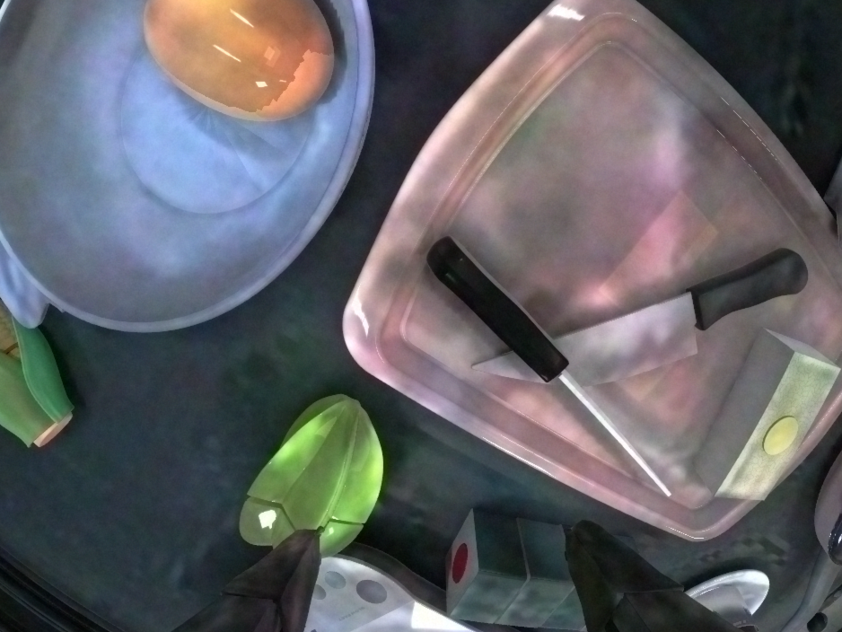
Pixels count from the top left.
What's the approach-axis offset to the dark green segmented block at <538, 557> from the fingertips (millimeters)?
41

Tell me how far the end effector's fingertips are from the black handled utensil at <460, 278>. I need it in millimeters.
71

what's the in-plane offset to the dark green segmented block at <538, 557> from the tool tip's line
I need it in millimeters. Use signs: + is right and up.
(41, -72)

How far do I shift left or right to line up with the knife at <667, 320> (millimeters)? Positive means right.
79

Measure how far the knife at <667, 320> sits above or below the gripper's centerline in the wrist view. I need it in millimeters. Count up as positive.
27

